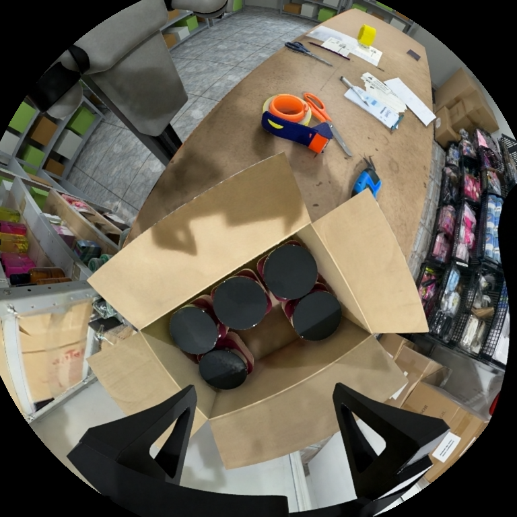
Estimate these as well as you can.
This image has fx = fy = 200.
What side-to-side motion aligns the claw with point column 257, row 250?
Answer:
It's 0.6 cm left.
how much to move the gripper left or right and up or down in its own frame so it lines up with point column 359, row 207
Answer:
You'd move 9.3 cm right and 12.5 cm up.
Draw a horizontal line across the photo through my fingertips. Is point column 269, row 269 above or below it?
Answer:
Point column 269, row 269 appears above the fingertips in the photo.
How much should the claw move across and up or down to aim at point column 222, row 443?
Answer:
5.8 cm left and 19.9 cm down, roughly.
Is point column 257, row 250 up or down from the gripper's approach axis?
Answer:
Move the gripper up.
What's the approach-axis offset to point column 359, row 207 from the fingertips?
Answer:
Around 8.2 cm to go.
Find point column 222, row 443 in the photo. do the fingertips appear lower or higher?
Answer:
In the photo, the fingertips appear higher than point column 222, row 443.
